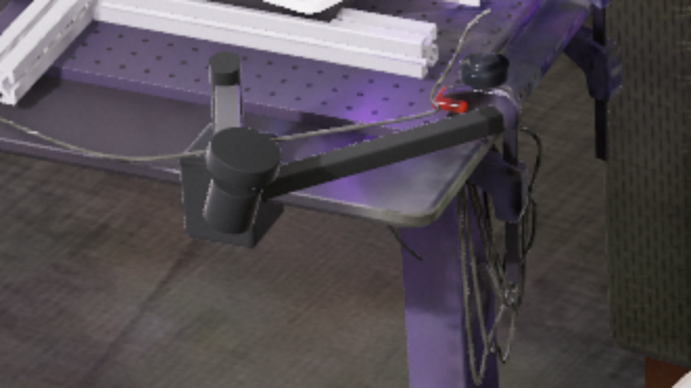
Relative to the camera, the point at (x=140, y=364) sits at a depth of 5.75 meters.
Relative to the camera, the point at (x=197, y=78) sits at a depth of 4.74 meters.
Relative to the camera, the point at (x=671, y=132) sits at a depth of 5.41 meters.
